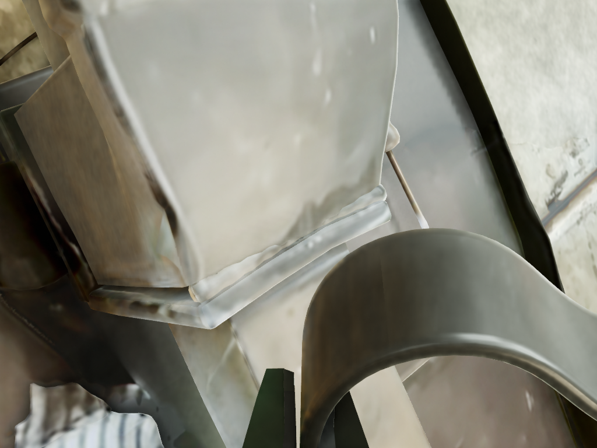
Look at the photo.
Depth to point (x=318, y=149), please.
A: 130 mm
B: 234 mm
B
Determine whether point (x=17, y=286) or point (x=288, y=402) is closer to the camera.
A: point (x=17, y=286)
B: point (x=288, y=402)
B
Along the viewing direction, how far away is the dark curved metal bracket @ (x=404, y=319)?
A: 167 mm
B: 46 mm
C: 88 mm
C
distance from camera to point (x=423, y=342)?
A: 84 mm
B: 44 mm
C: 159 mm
A
